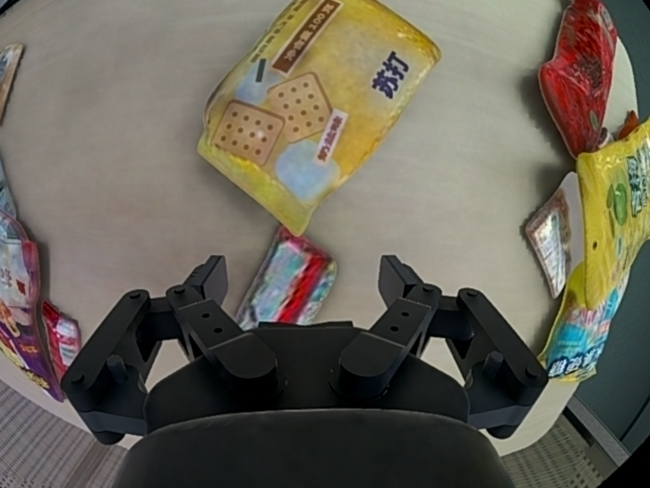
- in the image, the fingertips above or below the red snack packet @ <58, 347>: above
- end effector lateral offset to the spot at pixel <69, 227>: 9.5 inches to the left
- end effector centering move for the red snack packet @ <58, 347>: 11.9 inches to the left, 5.5 inches down
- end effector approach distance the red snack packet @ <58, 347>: 1.9 inches
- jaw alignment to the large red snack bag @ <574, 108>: 9.4 inches to the right, 4.9 inches up
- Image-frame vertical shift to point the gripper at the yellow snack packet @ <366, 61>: up
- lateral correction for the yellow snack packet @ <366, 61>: right
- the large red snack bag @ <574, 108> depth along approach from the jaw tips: 1.3 inches
